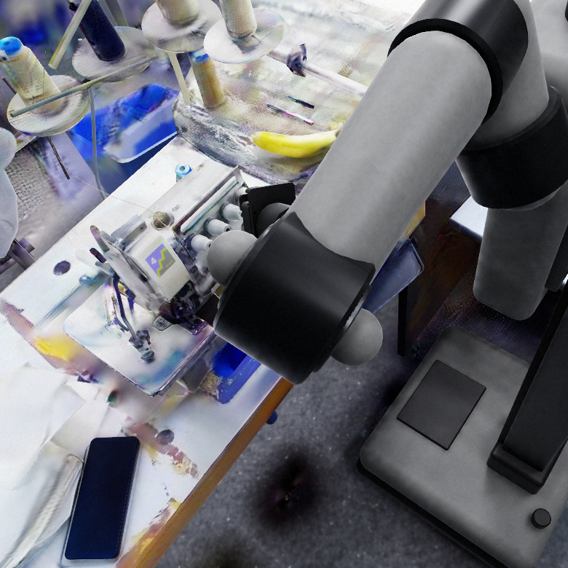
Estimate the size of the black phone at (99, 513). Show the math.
Real size ≈ 16.9 cm
Edge pixels: (90, 559), (115, 436)
Size in pixels = √((115 - 90)² + (559 - 436)²) = 126 px
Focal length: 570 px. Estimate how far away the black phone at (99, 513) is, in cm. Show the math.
Distance = focal length × real size / size in pixels = 570 × 16.9 / 126 = 76.5 cm
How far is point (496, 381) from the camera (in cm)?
146.8
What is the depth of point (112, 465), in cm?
82.8
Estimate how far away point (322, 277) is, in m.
0.303
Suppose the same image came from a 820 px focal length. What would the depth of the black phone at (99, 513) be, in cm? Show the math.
Distance = focal length × real size / size in pixels = 820 × 16.9 / 126 = 110.0 cm
